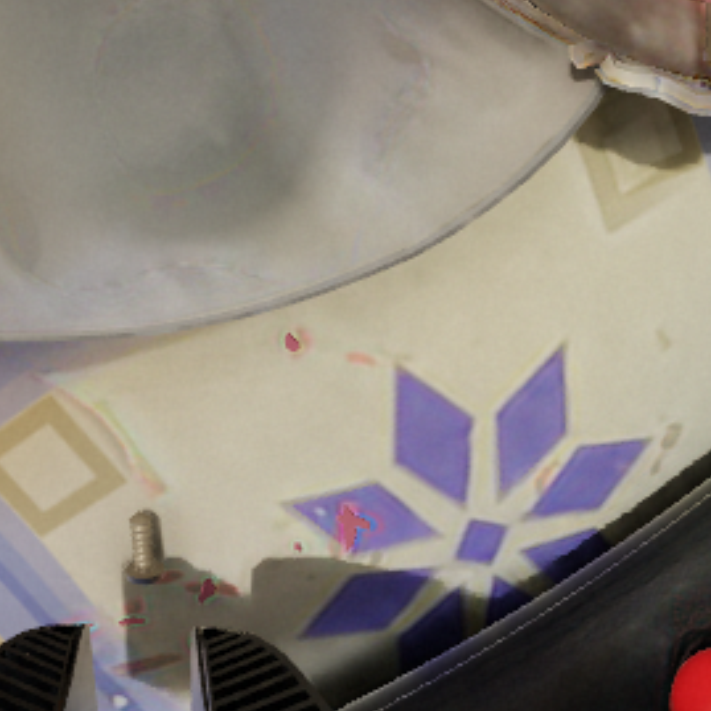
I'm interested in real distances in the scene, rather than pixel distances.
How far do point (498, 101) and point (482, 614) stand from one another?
0.123m

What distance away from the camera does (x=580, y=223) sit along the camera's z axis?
141mm

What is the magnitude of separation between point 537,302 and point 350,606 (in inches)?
3.12

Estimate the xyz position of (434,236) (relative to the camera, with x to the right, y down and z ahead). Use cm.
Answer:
(1.2, -1.7, 10.7)

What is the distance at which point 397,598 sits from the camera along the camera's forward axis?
0.164 metres

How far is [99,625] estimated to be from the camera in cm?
14.9

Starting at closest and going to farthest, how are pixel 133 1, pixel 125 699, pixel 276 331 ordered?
pixel 133 1 < pixel 276 331 < pixel 125 699

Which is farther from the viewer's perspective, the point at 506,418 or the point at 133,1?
the point at 506,418

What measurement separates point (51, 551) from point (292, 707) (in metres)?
0.069

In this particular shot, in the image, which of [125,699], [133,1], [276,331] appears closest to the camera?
[133,1]

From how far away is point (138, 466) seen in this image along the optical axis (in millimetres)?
137

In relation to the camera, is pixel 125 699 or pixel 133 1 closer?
pixel 133 1

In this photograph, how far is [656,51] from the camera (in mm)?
87

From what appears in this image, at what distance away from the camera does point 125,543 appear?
0.468 feet

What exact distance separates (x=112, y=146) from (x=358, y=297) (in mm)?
53

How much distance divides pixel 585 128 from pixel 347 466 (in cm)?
8.3

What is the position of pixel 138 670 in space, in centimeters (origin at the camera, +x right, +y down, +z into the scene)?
(-4.9, 7.5, 15.6)

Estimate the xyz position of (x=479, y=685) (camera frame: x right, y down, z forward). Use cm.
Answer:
(2.8, 6.5, 13.6)

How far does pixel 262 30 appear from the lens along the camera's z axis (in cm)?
10.5

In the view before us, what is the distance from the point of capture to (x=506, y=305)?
144 mm

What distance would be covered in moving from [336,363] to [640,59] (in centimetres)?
7.8

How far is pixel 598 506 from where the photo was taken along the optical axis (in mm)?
168
